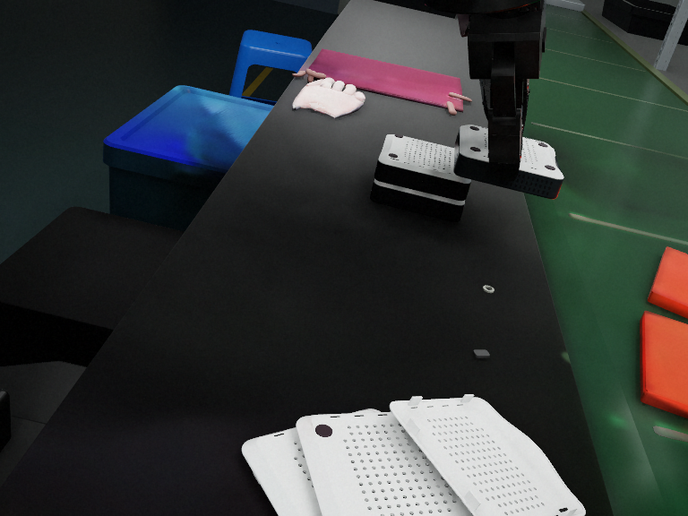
Input: Need depth of point 390,342 from the camera.
Output: 0.554 m
Input: Camera distance of the pale glove at 322,91?
Output: 1.052 m
Input: Less than 0.2 m between the lens and the white plastic cover at 478,467? Return a boolean.
Output: false
Input: Could you tell me how far apart the white plastic cover at 478,467 and the pale glove at 322,91 really are?
Output: 0.738 m
Input: how far away is point 576,100 from the camera in this shot
Output: 1.424 m
Input: Tell me the distance from the viewpoint to point 558,133.
Output: 1.183 m
